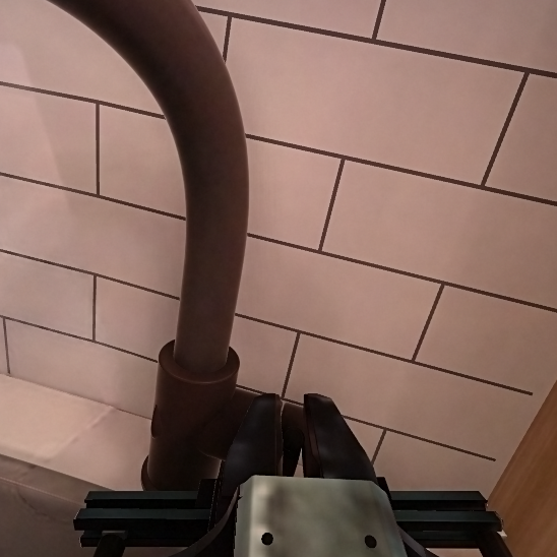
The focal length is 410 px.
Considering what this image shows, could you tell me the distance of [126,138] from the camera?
0.533 feet

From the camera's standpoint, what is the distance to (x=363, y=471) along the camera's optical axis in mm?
104

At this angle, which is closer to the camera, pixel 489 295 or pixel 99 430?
pixel 489 295

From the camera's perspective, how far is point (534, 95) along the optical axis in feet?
0.441

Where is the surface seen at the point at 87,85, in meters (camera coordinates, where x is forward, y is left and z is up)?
(0.158, 0.074, 0.074)

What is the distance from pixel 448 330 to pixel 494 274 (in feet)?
0.092

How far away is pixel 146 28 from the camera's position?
0.282 feet

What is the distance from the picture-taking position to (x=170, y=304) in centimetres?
18.6

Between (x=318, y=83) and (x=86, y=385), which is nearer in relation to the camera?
(x=318, y=83)

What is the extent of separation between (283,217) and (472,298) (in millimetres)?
80

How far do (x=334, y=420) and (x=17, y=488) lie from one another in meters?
0.133

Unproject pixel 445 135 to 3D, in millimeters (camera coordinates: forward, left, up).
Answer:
(143, -57, 49)

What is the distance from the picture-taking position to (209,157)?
115 millimetres

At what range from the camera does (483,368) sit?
0.170 meters

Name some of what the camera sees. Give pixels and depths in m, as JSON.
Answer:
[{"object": "tap spout", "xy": [192, 106], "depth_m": 0.104}]

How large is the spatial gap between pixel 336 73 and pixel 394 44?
0.020 m

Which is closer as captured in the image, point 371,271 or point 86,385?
point 371,271

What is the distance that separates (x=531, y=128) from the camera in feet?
0.452
